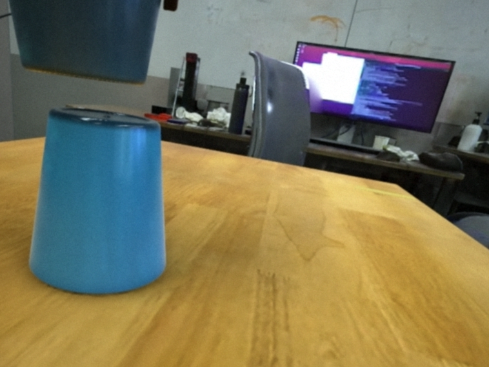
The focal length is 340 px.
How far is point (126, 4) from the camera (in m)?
0.135
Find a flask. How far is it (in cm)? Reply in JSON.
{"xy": [239, 92], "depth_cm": 166.6}
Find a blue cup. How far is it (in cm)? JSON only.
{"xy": [106, 252], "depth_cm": 16.9}
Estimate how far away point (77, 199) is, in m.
0.161
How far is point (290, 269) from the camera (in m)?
0.236
